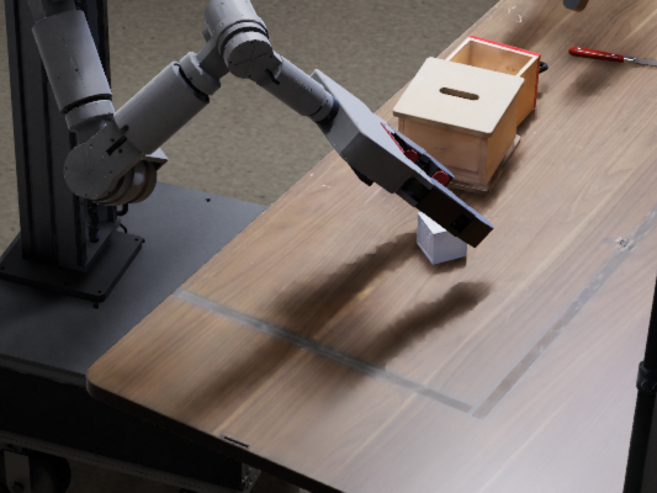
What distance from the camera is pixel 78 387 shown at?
4.827 metres

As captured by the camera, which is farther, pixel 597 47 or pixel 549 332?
pixel 597 47

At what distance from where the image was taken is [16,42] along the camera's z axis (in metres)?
4.758

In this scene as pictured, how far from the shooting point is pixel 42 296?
4962 millimetres

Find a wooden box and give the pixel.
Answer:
(471,152)

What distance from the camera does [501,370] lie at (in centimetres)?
409.5

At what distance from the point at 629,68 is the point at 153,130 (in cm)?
95.4

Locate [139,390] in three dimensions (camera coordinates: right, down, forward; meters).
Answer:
(-0.248, 0.189, 4.060)

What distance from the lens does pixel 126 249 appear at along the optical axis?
16.527ft

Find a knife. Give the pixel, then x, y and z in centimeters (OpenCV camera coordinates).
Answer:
(575, 53), at (37.5, -29.3, 468.6)

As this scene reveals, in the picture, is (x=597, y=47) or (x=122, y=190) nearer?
(x=122, y=190)

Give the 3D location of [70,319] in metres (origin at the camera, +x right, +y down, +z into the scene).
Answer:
(-0.410, 0.117, 4.914)

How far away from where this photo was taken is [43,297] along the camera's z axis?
16.272ft

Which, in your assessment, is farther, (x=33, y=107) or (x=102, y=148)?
(x=33, y=107)

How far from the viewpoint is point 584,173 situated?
4.453 metres

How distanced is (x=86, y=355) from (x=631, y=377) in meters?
1.089

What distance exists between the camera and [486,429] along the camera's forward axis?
399.9 cm

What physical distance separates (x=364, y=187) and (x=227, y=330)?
37.8 centimetres

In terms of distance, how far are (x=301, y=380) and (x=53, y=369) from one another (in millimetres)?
844
